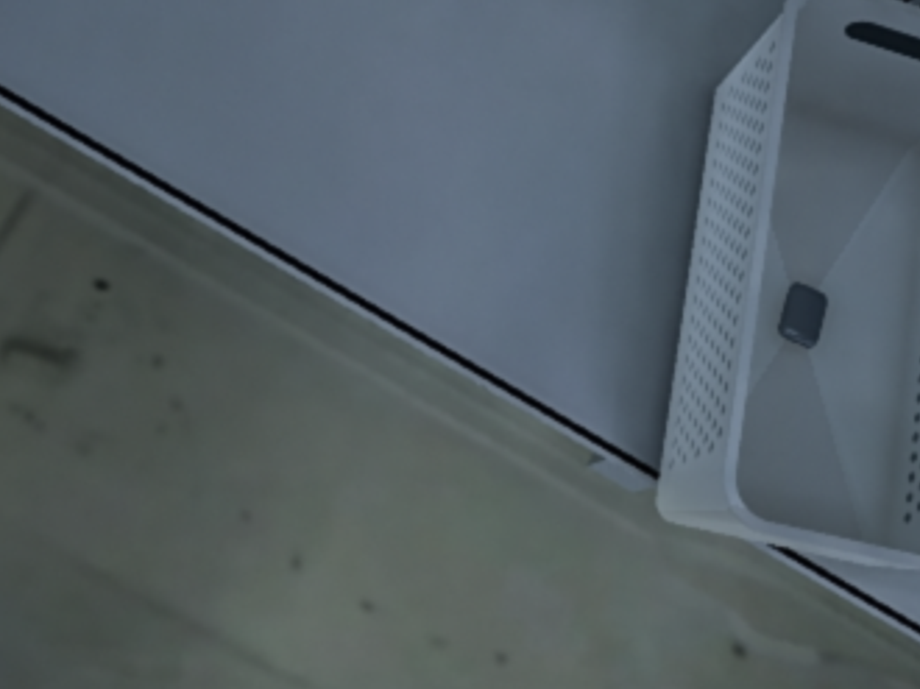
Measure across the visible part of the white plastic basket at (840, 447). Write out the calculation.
Real span ≈ 25.8 cm
Edges: (839, 560), (919, 6)
Span in the image = √((919 - 839)² + (560 - 6)²) = 560 px
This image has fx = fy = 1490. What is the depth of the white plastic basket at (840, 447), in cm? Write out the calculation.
Distance = focal length · real span / span in the image = 1490 · 25.8 / 560 = 68.6 cm
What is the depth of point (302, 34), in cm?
69.8
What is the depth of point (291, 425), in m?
0.77
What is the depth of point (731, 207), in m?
0.69
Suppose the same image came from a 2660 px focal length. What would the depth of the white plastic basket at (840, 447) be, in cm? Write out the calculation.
Distance = focal length · real span / span in the image = 2660 · 25.8 / 560 = 122.5 cm
